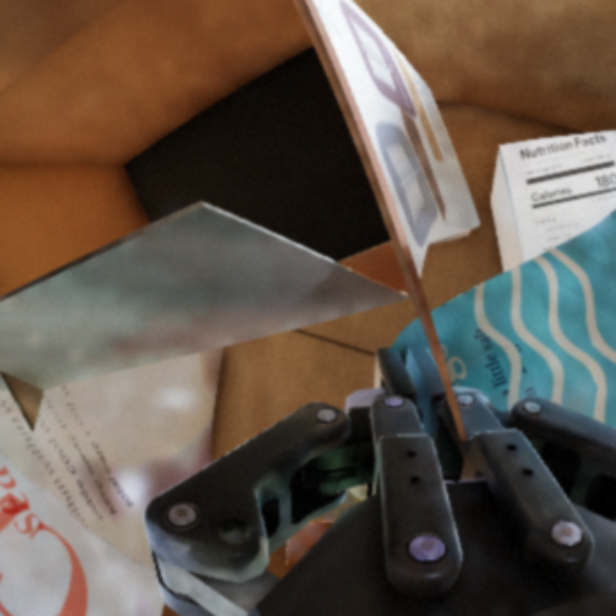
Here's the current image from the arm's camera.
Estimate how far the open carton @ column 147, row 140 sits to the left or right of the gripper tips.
Left by 10.6 cm.

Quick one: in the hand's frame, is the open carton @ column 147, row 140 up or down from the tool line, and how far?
Up by 8.2 cm.

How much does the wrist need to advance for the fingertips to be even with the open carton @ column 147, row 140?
Around 6.8 cm.

